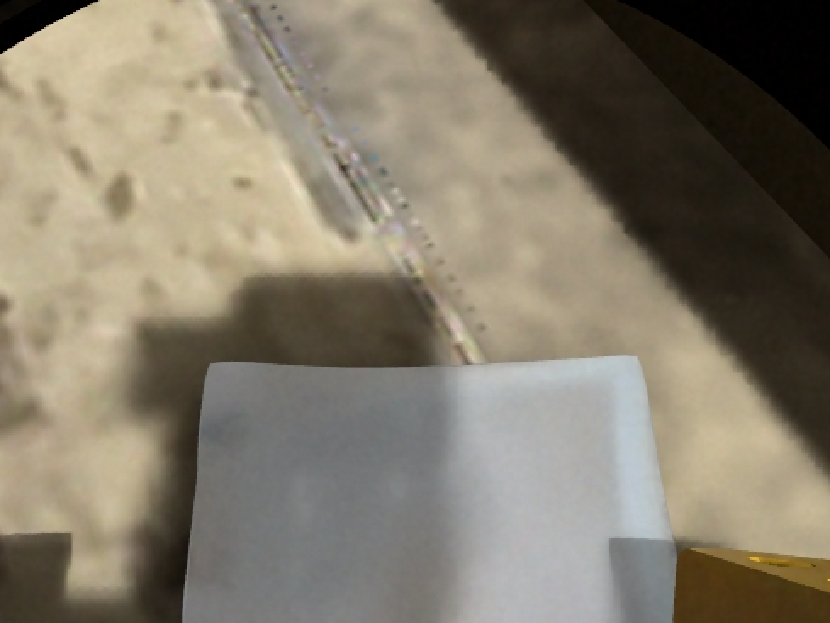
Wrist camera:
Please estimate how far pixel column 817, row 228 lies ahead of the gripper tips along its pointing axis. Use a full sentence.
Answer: In the pointing direction, the distance still to close between the jaws and pixel column 817, row 228 is 6.3 cm.
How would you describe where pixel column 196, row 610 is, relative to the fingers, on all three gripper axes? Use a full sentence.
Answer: The three-part move needed to put the fingertips on pixel column 196, row 610 is 2.3 cm left, 1.5 cm down and 1.7 cm forward.
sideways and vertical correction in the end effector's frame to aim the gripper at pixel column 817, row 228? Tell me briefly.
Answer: Move 10.6 cm right and 4.5 cm up.
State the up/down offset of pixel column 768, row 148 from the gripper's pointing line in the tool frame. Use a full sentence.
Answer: The gripper-frame vertical offset from the gripper line to pixel column 768, row 148 comes out to 6.3 cm up.
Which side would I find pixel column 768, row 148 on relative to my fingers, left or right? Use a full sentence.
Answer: In the photo, pixel column 768, row 148 is found to the right of the gripper.
